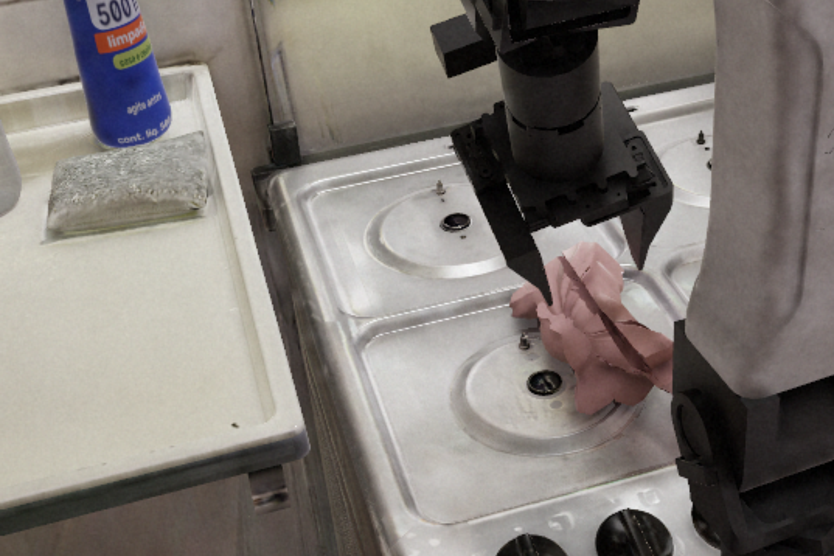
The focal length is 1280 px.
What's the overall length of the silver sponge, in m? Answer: 0.120 metres
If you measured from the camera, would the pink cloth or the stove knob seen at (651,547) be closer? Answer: the stove knob
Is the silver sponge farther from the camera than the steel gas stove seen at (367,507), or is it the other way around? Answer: the silver sponge
